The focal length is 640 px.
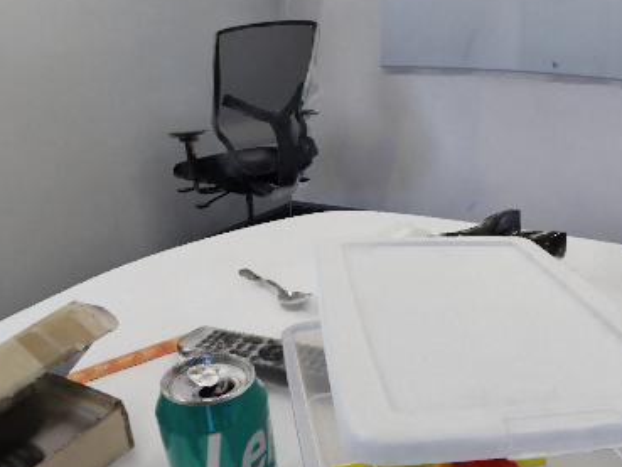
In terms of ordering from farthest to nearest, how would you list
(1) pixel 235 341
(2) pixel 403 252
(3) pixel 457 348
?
(1) pixel 235 341 → (2) pixel 403 252 → (3) pixel 457 348

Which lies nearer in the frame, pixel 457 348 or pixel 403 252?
pixel 457 348

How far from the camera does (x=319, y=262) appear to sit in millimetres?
505

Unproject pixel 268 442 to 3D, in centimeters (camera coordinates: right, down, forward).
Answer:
(-2.6, 11.6, 34.6)

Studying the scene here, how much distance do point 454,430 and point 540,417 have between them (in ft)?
0.143

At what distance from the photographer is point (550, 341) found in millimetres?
356

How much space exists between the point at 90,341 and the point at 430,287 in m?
0.247

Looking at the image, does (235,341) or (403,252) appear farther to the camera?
(235,341)

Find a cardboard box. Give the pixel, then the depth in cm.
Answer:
(9,380), 38.1 cm

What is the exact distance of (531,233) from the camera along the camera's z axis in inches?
31.31

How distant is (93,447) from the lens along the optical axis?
44.2 cm

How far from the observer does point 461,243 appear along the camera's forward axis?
0.559 meters

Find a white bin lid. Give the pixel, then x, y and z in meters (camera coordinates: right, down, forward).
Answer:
[476,311], at (0.108, 0.050, 0.407)

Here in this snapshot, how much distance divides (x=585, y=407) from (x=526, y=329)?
105mm

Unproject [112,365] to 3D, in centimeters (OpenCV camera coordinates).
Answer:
(-20.2, 12.5, 61.1)

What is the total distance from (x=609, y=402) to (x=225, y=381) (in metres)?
0.204

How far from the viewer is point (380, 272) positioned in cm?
48.8

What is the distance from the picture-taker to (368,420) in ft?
0.890

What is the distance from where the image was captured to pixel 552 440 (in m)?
0.258
